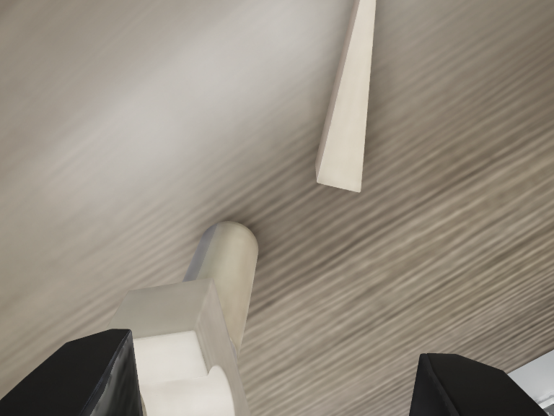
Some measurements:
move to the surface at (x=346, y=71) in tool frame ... right 2.7 cm, up 3.2 cm and forward 13.1 cm
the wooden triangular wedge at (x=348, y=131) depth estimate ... 21.1 cm
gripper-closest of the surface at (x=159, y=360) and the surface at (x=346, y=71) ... the surface at (x=159, y=360)
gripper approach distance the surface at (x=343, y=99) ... 13.0 cm
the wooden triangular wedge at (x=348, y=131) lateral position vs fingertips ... right 2.9 cm
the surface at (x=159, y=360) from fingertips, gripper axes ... left 3.2 cm, down 2.7 cm and forward 3.7 cm
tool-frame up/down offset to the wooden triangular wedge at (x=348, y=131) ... up 0.9 cm
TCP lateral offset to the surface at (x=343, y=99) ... right 2.6 cm
